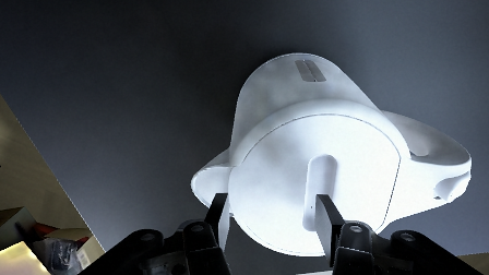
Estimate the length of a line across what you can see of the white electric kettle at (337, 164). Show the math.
Actual size ~ 12.0 cm
Edge pixels: (281, 253), (375, 104)
Size in the image = sqrt((375 - 281)**2 + (253 - 104)**2) = 176 px
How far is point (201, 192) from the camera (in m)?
0.187
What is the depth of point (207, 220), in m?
0.122
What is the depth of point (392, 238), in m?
0.106
